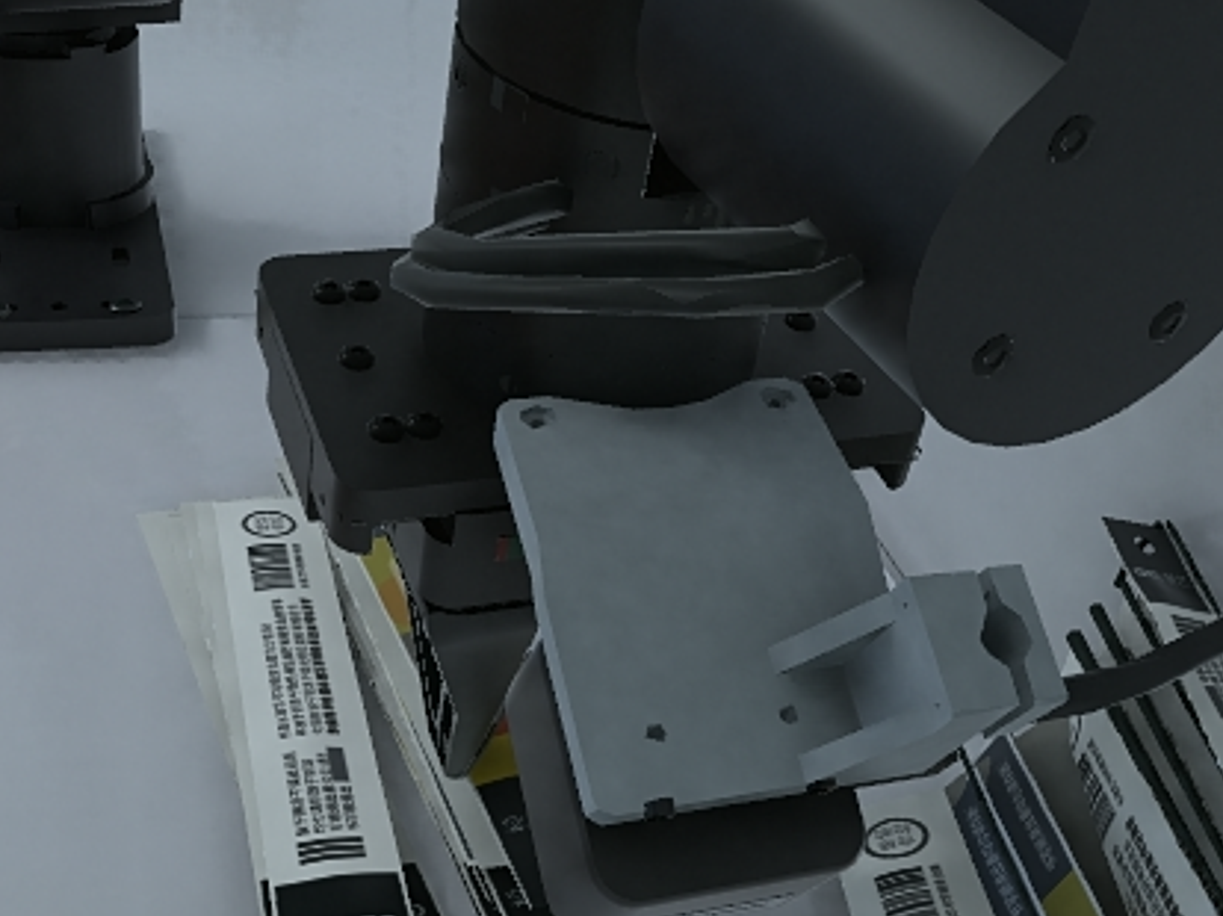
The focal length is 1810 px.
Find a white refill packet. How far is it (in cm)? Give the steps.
Position in the image: (329, 870)
Opposite edges: (251, 766), (372, 749)
Size in pixels = √((372 - 251)² + (766 - 749)²) = 122 px
True size ≈ 2.6 cm
Distance = focal length × true size / size in pixels = 1810 × 2.6 / 122 = 38.6 cm
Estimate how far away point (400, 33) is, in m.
0.862
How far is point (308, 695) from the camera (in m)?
0.401
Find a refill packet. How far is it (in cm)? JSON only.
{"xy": [211, 687], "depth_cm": 41.7}
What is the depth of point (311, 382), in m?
0.289
